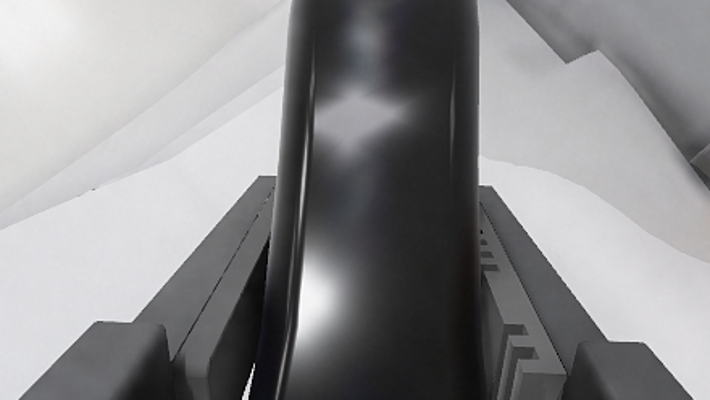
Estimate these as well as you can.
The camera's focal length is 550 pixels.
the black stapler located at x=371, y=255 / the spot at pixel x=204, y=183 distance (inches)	4.1
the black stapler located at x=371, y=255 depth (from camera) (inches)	2.3
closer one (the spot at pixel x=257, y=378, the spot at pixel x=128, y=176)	spot at pixel x=257, y=378
